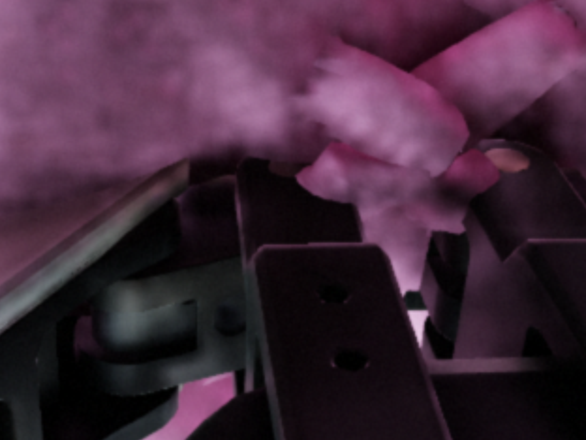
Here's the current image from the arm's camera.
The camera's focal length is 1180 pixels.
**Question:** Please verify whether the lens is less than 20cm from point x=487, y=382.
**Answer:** Yep.

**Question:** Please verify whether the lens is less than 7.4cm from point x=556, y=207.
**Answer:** Nope.

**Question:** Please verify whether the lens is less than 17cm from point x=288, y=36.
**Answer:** Yep.

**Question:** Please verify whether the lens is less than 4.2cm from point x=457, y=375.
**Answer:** Nope.

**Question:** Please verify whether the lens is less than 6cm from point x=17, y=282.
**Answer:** Nope.

